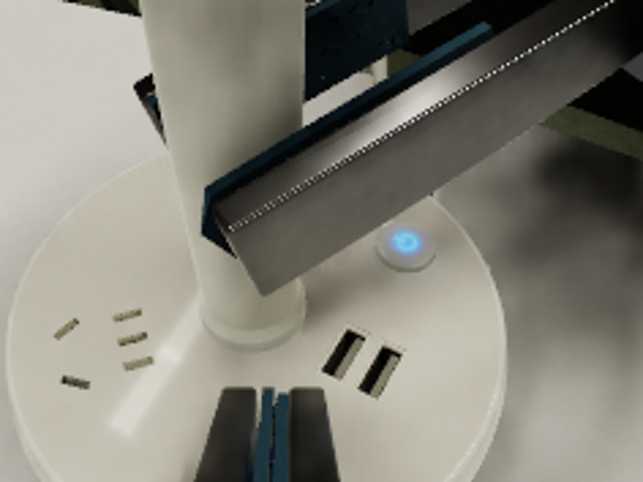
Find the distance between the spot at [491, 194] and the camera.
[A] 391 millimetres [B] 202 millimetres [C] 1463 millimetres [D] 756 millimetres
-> B
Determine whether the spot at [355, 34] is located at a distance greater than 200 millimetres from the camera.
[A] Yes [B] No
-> B
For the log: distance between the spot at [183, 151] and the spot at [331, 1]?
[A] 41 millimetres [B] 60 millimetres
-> A
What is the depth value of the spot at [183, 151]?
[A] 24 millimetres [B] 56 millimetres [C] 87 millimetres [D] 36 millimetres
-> C
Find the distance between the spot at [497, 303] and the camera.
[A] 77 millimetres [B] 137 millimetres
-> B
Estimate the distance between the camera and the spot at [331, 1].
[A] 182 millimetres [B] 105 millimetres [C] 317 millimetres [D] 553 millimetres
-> B
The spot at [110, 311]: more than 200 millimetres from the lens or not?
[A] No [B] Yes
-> A
